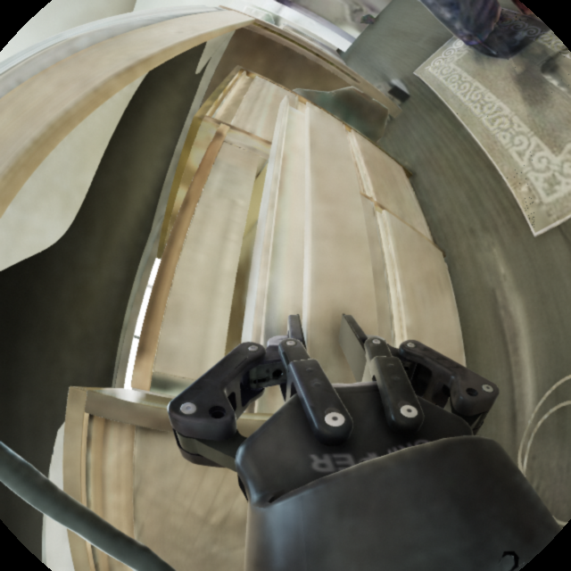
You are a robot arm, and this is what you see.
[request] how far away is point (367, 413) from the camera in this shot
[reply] 7.8 cm
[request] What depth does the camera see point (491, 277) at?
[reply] 51.5 cm
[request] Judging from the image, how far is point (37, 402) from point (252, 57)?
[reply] 134.0 cm
